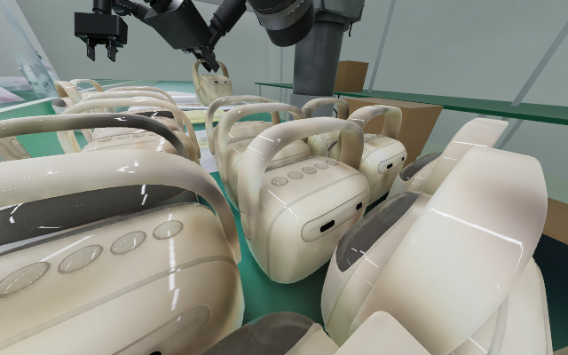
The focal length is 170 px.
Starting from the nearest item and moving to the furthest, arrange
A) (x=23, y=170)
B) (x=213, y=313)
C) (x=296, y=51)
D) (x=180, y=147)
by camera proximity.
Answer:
(x=23, y=170) < (x=213, y=313) < (x=180, y=147) < (x=296, y=51)

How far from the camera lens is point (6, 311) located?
0.162 feet

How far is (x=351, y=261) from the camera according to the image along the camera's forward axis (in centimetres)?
7.4

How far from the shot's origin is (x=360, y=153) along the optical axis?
5.74 inches

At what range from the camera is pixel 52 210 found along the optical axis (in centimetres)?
9.1

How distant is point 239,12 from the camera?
0.733 meters

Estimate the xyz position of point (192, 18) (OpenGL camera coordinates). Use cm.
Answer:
(-19.2, 33.3, -35.0)

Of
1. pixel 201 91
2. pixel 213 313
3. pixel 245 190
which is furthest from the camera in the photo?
pixel 201 91

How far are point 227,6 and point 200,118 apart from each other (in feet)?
1.754

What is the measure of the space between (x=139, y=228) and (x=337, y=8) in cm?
65.1

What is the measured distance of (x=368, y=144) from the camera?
7.59 inches

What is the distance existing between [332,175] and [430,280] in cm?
8.9

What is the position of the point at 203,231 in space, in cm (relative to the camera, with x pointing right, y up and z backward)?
(-3.9, -2.6, -8.1)

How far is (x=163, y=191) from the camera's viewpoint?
117 millimetres

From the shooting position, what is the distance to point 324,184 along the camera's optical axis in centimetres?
11.8

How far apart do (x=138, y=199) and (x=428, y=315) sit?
14.9 centimetres

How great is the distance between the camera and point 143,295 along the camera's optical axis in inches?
2.23

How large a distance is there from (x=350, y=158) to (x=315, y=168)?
42 mm

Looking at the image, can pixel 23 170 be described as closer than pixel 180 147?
Yes

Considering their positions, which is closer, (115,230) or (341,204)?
(115,230)

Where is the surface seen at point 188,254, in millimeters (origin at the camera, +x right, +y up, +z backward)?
(-39, -32, -69)

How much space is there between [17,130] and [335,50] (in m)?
0.666

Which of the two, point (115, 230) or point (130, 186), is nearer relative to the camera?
point (115, 230)
